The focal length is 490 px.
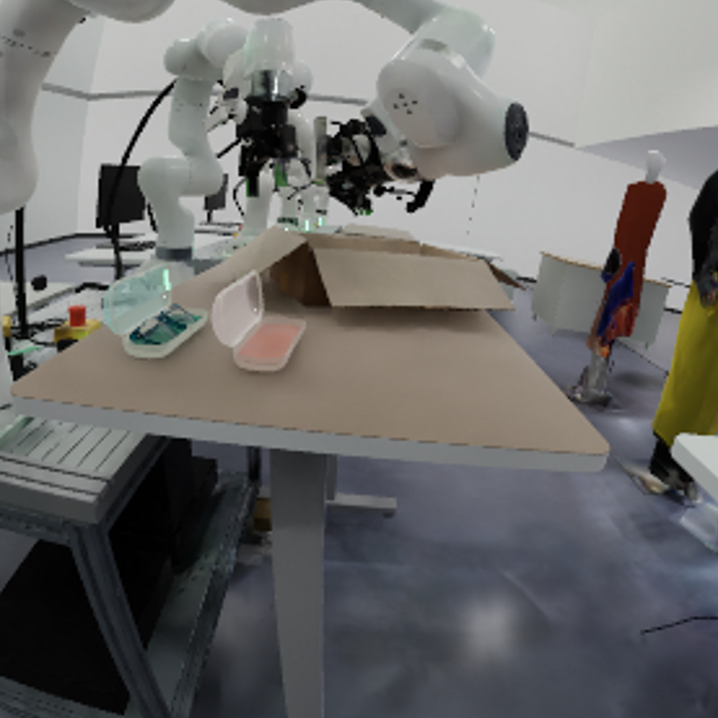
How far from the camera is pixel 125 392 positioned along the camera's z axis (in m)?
0.429

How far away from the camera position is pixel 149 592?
39.01 inches

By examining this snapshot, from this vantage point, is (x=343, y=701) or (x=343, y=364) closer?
(x=343, y=364)

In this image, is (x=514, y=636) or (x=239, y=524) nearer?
(x=514, y=636)

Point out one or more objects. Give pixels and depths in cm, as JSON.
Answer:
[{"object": "brown cardboard box", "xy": [304, 276], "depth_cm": 77.7}, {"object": "green glasses case", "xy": [141, 301], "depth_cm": 59.2}, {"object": "pink glasses case", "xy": [239, 307], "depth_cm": 60.1}]

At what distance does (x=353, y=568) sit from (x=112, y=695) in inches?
34.43

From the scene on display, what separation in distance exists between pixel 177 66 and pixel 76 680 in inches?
53.89

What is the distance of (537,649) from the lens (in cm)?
114.2

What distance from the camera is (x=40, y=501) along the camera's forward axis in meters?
0.503

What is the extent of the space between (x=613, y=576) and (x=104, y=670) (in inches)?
61.69

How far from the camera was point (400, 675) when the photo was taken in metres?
1.066

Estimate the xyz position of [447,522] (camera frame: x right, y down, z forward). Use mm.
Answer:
(314, 600, 1721)

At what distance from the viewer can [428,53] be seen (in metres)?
0.438

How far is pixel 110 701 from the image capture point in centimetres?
72.9

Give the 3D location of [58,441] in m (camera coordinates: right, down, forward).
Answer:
(-0.428, 0.103, 0.604)

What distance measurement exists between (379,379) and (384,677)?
93.7 centimetres

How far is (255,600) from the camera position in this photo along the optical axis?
50.60 inches

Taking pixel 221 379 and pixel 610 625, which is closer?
pixel 221 379
